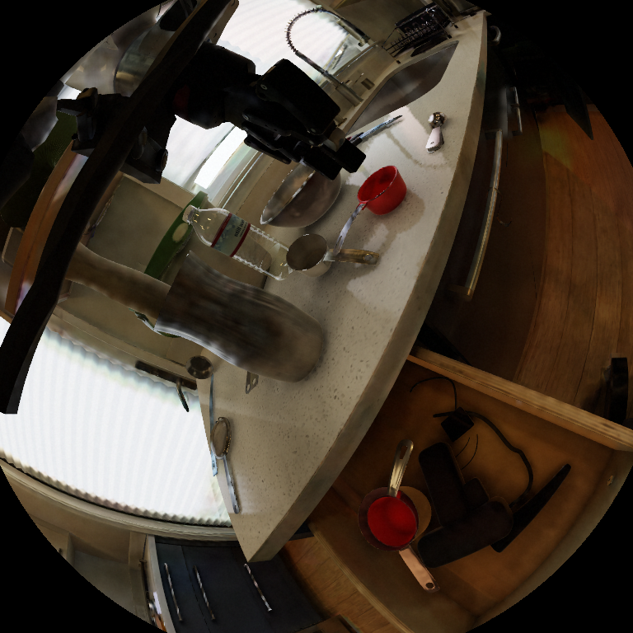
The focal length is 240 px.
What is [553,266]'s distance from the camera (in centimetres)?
69.2

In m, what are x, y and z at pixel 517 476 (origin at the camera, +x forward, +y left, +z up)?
(0.151, -0.214, -0.171)

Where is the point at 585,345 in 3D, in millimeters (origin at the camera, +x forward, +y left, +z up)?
(496, -1026, -112)

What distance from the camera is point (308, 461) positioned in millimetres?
197

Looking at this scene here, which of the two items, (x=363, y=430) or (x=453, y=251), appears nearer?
(x=363, y=430)

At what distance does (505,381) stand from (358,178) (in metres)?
0.374

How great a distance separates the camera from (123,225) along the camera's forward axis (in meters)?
0.513

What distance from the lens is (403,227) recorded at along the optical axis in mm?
232

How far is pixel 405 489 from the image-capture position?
0.220 metres

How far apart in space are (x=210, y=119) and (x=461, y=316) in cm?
35.1

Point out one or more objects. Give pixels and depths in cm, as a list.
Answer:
- measuring spoons [437, 119]: 23.4 cm
- red measuring cup [376, 187]: 28.0 cm
- metal container [205, 293]: 18.4 cm

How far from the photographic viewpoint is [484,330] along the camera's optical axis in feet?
1.133

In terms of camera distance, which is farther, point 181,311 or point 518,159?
point 518,159

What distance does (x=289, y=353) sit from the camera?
223 mm

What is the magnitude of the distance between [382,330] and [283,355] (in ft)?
0.304

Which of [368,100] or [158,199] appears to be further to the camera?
[368,100]

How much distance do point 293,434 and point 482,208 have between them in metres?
0.392

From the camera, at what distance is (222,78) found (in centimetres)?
10.2
